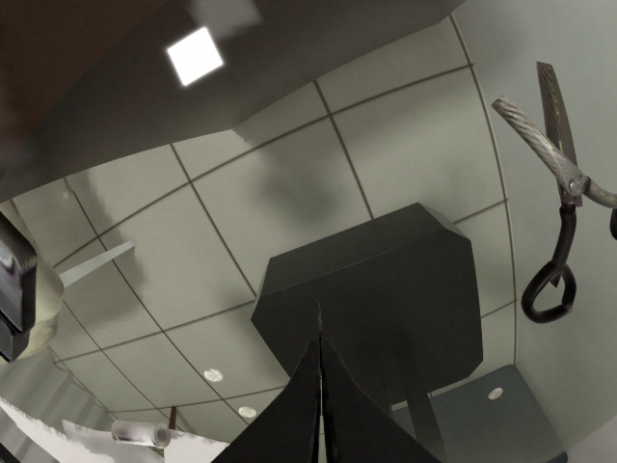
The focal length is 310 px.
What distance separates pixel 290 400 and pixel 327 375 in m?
0.015

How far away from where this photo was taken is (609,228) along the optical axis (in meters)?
0.122

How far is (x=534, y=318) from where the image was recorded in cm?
13.4

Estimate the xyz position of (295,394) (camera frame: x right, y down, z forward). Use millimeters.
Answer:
(-3, 38, 65)

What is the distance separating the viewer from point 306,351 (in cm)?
9.2

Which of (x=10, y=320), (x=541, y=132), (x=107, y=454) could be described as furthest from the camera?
(x=107, y=454)

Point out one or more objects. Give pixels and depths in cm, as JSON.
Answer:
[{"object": "white thread spool", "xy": [153, 430], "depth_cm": 17.3}, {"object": "black handled scissors", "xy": [576, 182], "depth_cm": 10.6}]

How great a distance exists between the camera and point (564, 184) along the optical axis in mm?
110

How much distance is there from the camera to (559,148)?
0.346 ft

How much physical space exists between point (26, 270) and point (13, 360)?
111 mm

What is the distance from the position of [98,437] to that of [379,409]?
31.5cm

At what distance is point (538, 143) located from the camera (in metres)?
0.105

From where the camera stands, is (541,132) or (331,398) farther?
(541,132)

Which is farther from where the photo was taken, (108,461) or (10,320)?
(108,461)

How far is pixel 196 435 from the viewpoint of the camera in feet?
0.624

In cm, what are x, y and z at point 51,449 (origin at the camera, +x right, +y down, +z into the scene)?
(-35.6, 30.1, 24.2)

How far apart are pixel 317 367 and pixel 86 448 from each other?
34.5cm

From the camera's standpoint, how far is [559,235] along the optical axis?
0.122 meters
